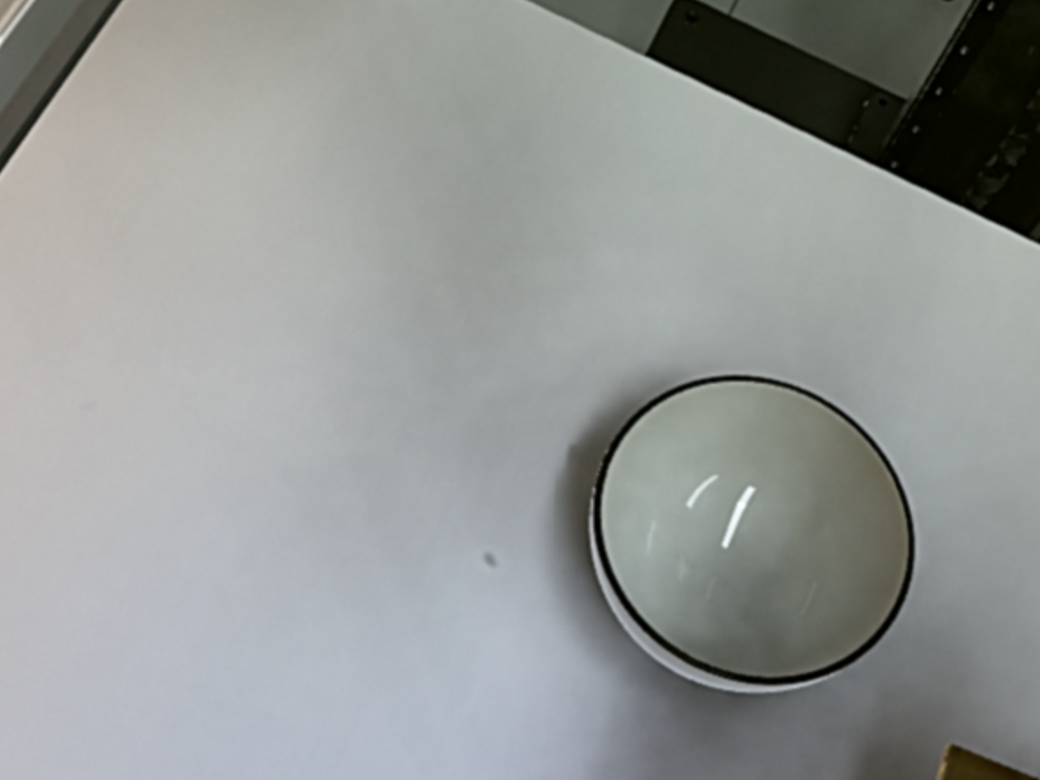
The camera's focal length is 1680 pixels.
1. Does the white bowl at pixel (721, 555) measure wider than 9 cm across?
yes
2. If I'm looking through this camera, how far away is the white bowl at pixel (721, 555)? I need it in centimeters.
62.5
